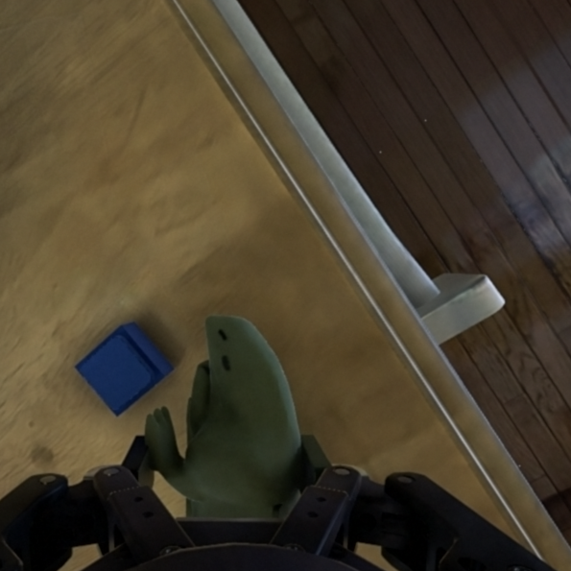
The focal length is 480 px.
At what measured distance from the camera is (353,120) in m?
1.138

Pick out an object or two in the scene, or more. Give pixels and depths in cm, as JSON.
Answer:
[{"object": "green toy dinosaur", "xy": [253, 410], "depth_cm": 17.1}, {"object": "blue toy brick", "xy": [113, 377], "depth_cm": 20.7}]

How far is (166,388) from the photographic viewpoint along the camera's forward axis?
0.231 metres

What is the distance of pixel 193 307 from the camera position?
0.231m

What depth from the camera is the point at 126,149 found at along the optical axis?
0.230 meters

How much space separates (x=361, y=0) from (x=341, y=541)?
1215mm

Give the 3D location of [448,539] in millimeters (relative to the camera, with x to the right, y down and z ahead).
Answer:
(41, 65, 120)

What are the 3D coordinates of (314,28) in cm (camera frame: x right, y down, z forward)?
(4.9, -54.4, 113.5)

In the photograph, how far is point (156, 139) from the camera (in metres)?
0.230

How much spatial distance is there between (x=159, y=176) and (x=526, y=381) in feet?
3.688

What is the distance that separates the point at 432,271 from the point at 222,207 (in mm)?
975

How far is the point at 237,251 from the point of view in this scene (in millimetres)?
230

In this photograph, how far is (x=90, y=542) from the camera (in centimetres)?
13.1

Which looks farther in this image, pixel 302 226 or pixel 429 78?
pixel 429 78

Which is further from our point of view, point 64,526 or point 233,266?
point 233,266

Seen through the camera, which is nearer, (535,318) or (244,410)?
(244,410)

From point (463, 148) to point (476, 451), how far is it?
1.014 m

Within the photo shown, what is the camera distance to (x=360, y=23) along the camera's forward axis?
3.726ft
